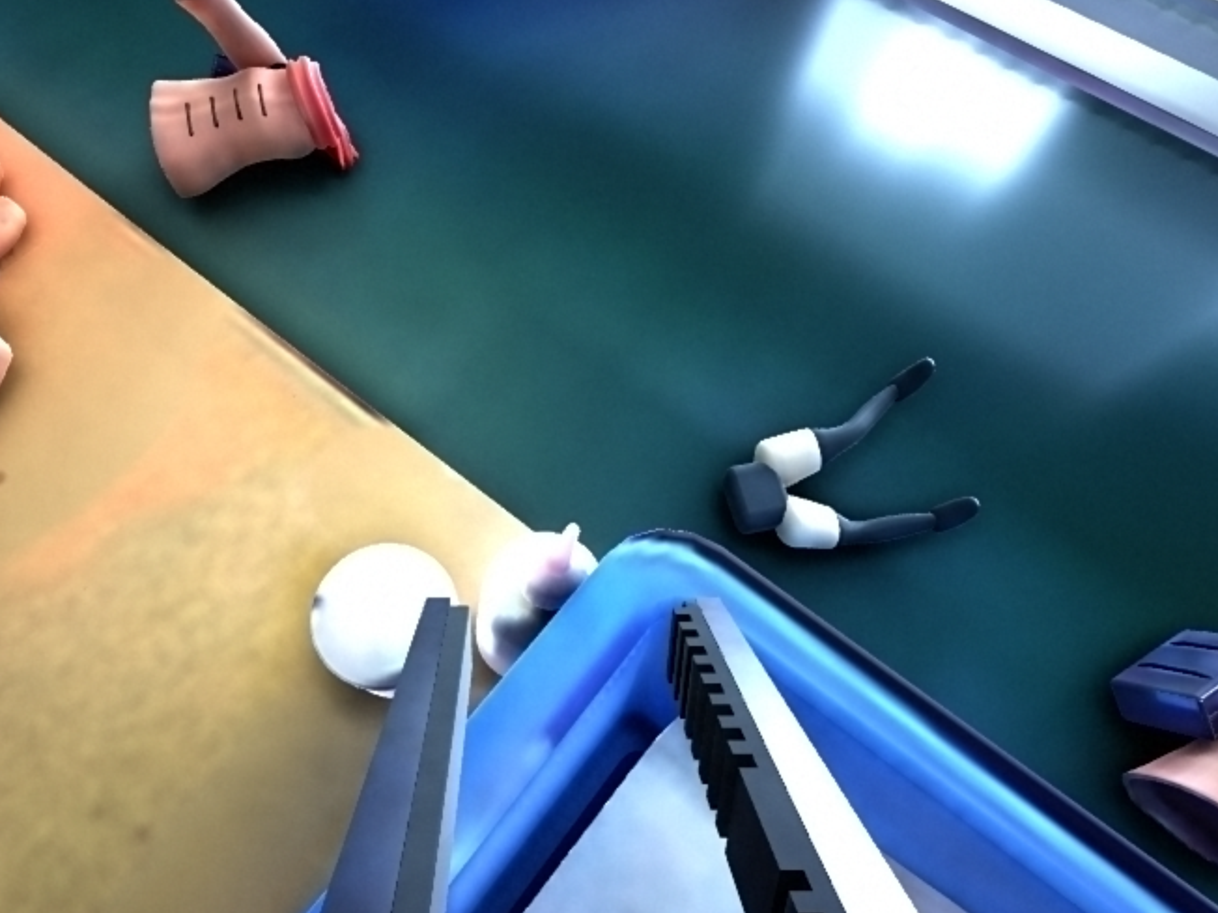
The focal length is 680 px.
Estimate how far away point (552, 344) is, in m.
0.295
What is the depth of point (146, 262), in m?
0.283
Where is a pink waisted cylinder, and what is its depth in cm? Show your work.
Location: (288, 116)
Opposite edges: (151, 92), (315, 63)
Size in pixels = √((315 - 151)² + (92 - 63)²) = 167 px
True size ≈ 7.3 cm
Distance from the camera = focal length × true size / size in pixels = 680 × 7.3 / 167 = 29.7 cm
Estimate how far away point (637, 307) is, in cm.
30.3
